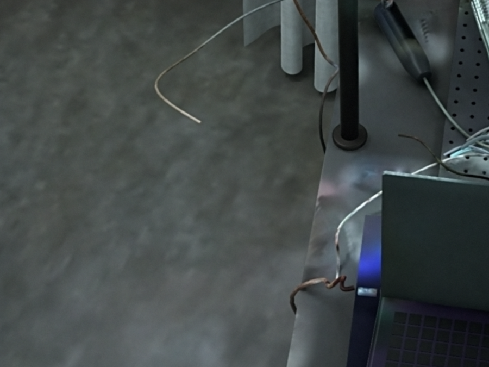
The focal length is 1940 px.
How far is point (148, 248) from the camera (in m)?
3.743
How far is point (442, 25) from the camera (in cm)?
293.8
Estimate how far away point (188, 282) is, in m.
3.692
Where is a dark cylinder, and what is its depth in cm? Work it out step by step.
Location: (390, 18)
Edge pixels: (390, 46), (413, 33)
Size in pixels = √((413 - 390)² + (46 - 33)²) = 26 px
True size ≈ 3.9 cm
Distance = focal length × true size / size in pixels = 1940 × 3.9 / 26 = 291.0 cm
